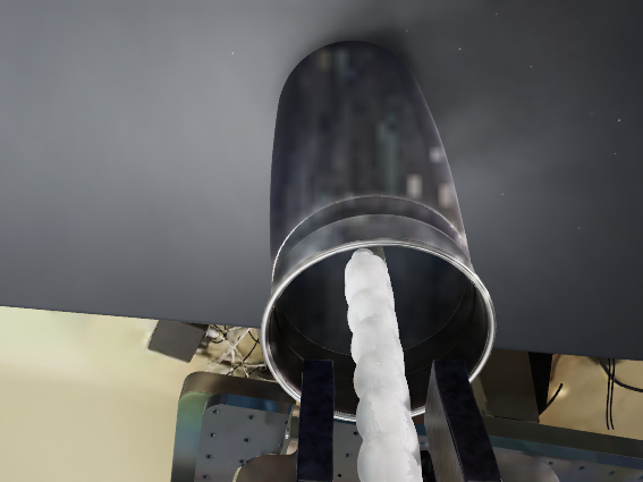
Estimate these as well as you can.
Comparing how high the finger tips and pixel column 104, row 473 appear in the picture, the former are higher.
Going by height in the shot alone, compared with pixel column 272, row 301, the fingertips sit lower.
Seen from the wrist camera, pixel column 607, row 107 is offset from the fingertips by 171 mm to the right.
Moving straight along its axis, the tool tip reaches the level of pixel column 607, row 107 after 291 mm.
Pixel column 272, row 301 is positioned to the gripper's left.
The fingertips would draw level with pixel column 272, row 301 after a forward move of 58 mm.
